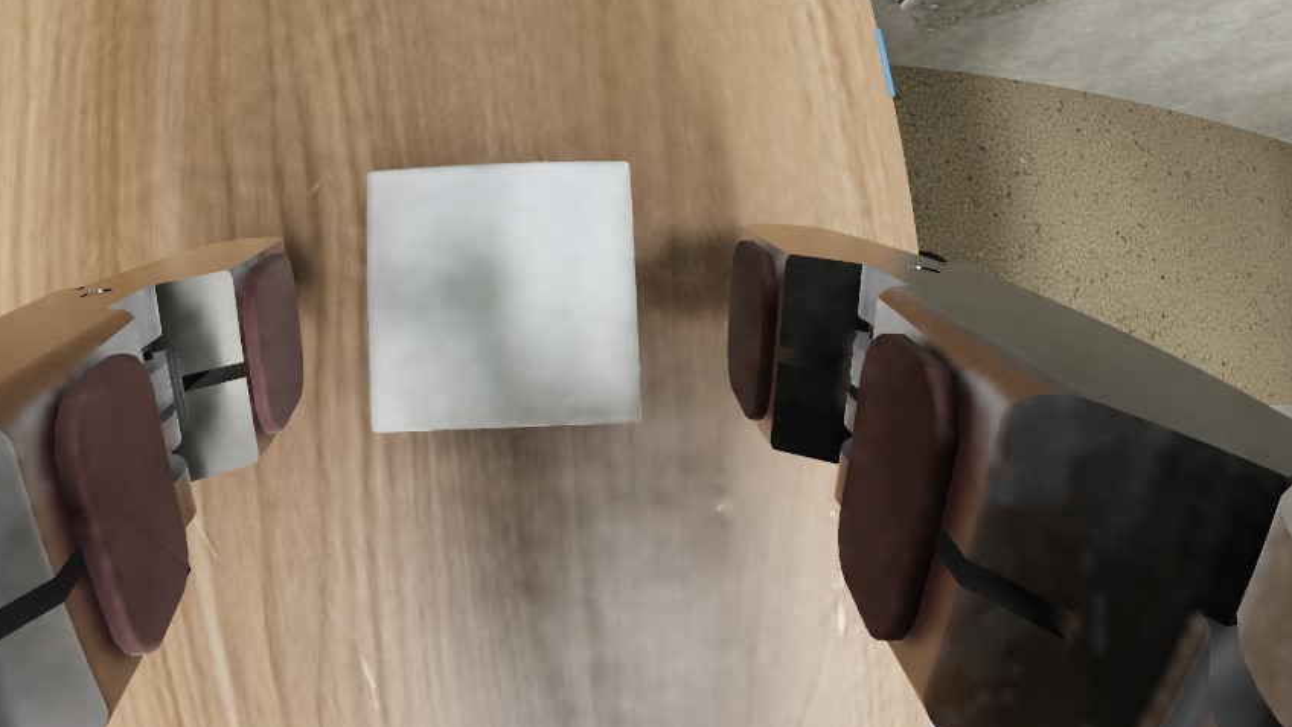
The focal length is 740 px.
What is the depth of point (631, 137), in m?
0.19
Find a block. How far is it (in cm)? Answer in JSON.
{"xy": [529, 259], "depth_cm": 14.1}
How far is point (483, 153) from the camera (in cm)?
19.0
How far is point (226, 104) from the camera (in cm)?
18.6
